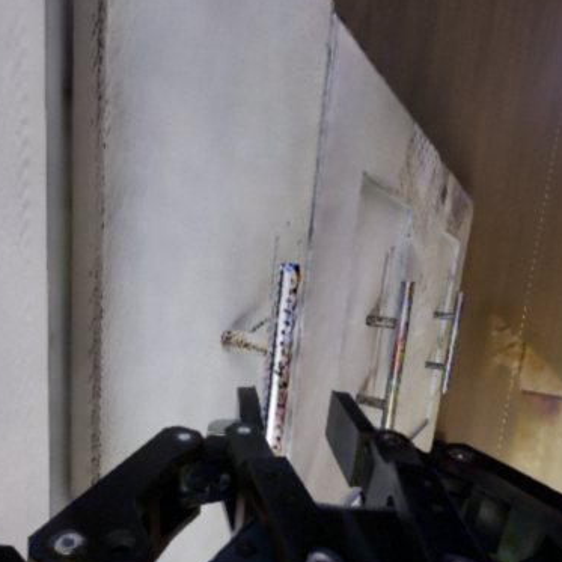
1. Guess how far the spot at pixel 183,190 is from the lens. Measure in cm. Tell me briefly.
The depth of the spot at pixel 183,190 is 16.4 cm.
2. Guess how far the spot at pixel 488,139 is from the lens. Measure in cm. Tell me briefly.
The depth of the spot at pixel 488,139 is 88.0 cm.
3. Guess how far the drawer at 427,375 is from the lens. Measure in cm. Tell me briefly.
The depth of the drawer at 427,375 is 66.7 cm.
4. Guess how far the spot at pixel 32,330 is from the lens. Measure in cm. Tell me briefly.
The depth of the spot at pixel 32,330 is 9.7 cm.
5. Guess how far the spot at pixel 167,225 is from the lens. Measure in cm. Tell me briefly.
The depth of the spot at pixel 167,225 is 15.8 cm.
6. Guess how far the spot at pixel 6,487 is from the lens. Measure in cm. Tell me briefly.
The depth of the spot at pixel 6,487 is 9.0 cm.
